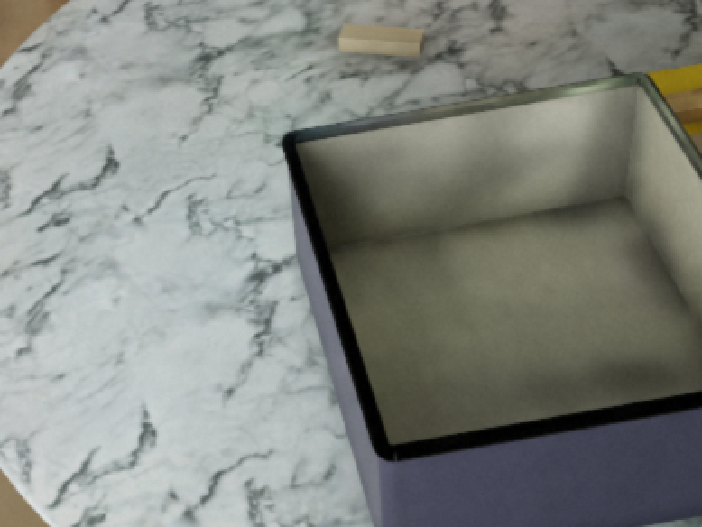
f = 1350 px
The open box at (x=578, y=249) is how far from the camera in centimetres? Answer in JSON. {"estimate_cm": 101.0}
What's the range from the camera to the point at (x=545, y=475) in centimetres? Answer in JSON. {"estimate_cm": 77.2}
The point at (x=434, y=215) is how far from the camera in centimetres? Answer in JSON. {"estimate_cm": 102.3}
Can you see whether the point at (x=329, y=293) or the point at (x=650, y=114) is farther from the camera? Answer in JSON. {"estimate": "point at (x=650, y=114)"}
At what distance from the camera does the point at (x=643, y=125) appear in centimetres? Answer in JSON. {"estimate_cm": 99.2}
